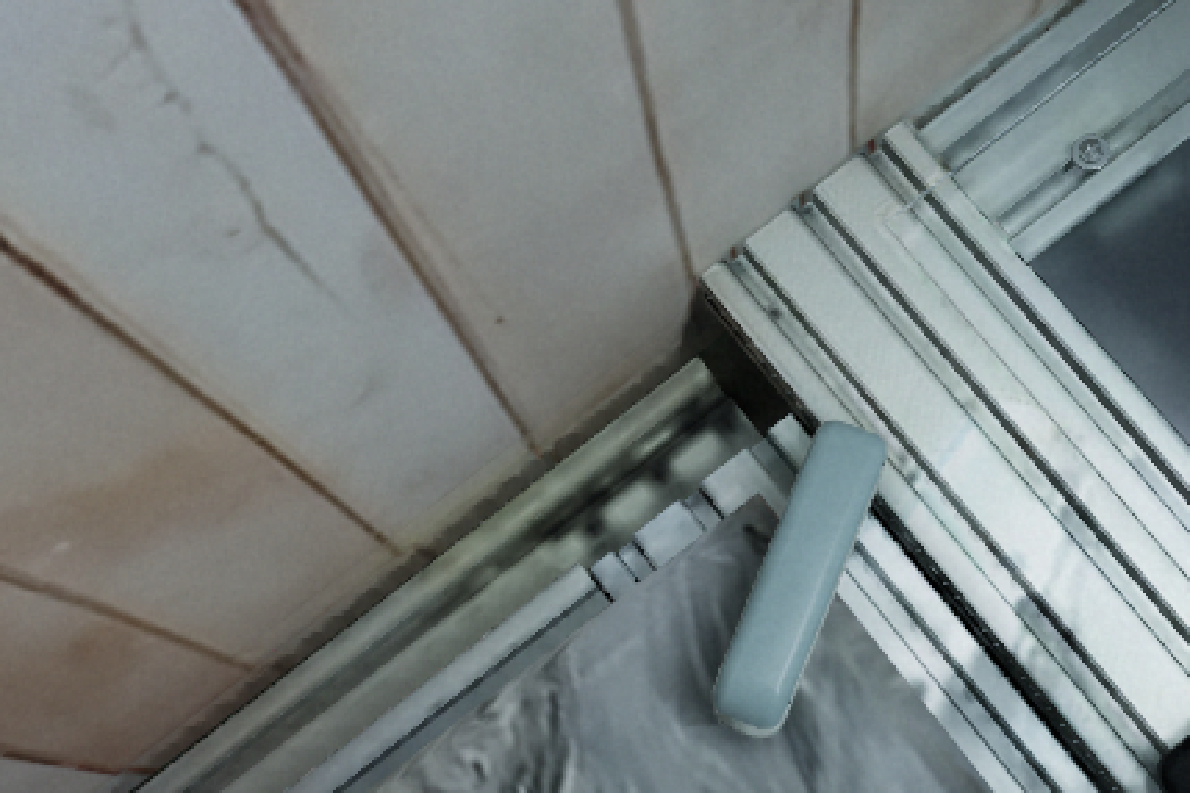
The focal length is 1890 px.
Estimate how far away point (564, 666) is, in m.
0.649
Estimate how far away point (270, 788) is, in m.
0.701
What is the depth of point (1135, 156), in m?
0.635
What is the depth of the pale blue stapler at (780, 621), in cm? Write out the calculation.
Actual size ≈ 10.8 cm
Edges: (737, 731), (859, 427)
Apparent size = √((859 − 737)² + (731 − 427)²) = 328 px
Distance = focal length × actual size ÷ apparent size = 1890 × 10.8 ÷ 328 = 62.2 cm
